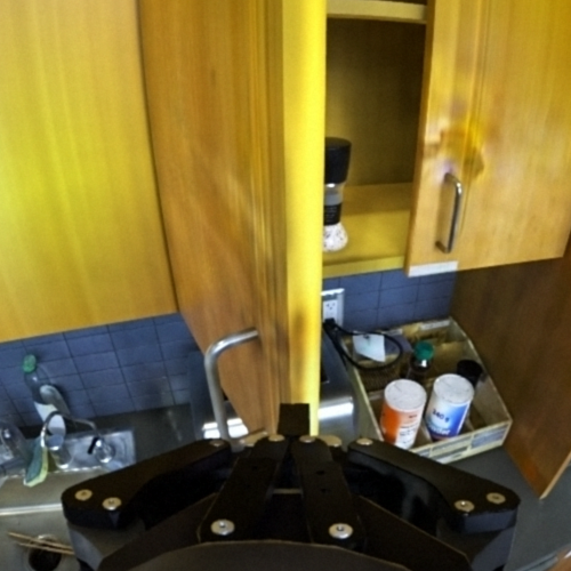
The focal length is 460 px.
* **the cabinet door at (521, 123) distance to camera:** 20 in
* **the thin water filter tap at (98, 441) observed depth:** 34 in
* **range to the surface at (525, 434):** 32 in
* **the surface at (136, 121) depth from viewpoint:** 17 in
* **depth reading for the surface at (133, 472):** 5 in
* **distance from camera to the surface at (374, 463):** 5 in
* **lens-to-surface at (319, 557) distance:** 2 in
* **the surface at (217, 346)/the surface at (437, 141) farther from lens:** the surface at (437, 141)
